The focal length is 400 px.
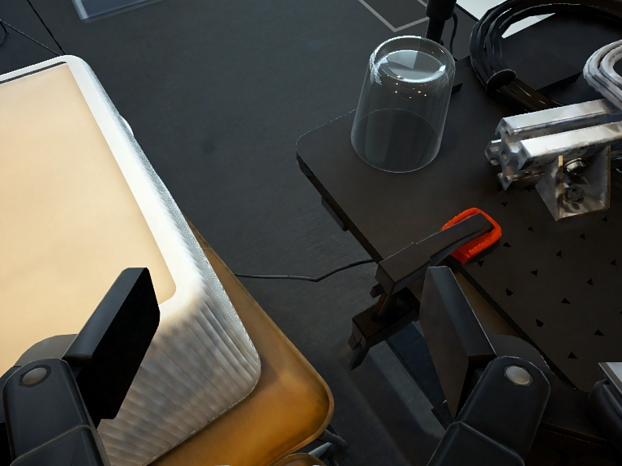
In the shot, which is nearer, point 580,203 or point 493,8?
point 580,203

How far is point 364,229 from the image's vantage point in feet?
0.99

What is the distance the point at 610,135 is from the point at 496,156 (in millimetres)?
73

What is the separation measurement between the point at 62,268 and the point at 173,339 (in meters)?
0.07

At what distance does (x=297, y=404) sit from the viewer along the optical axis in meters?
0.32

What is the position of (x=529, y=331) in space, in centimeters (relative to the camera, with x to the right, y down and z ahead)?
(13.8, 6.2, 25.3)

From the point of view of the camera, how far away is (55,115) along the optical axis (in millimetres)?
288

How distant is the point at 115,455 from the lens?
260 mm

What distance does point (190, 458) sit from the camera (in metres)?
0.30

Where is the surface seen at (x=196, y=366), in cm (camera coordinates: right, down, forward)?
(-6.9, 8.0, 24.1)

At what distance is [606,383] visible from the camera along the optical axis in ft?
0.26

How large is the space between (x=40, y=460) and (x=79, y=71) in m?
0.33

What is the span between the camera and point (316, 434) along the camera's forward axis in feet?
1.01

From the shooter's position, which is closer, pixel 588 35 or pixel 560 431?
pixel 560 431

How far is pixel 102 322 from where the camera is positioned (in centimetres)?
9.8

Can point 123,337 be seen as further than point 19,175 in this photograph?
No

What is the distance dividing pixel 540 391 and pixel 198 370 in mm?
213
